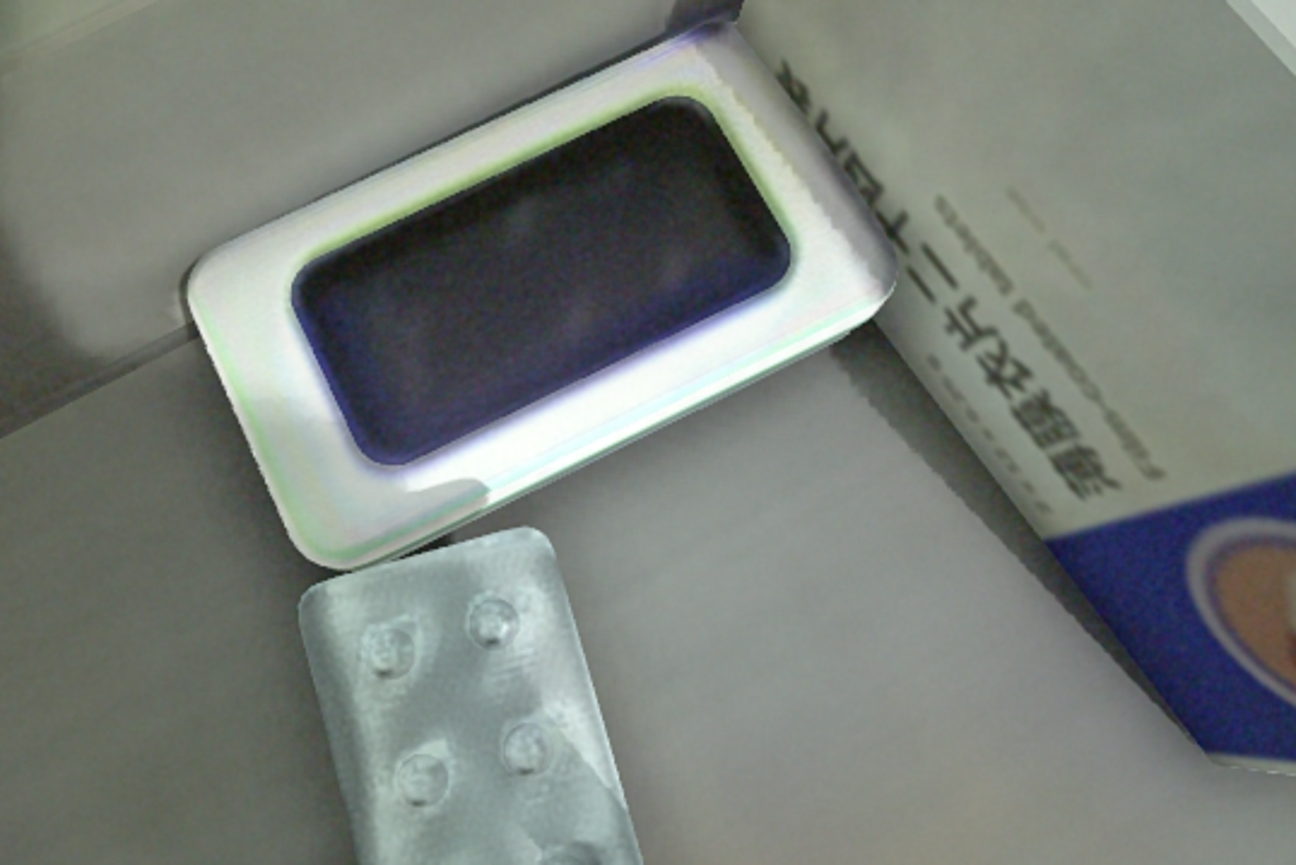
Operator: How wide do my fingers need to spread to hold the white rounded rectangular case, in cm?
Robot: 5
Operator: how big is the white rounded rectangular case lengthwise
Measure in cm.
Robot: 10
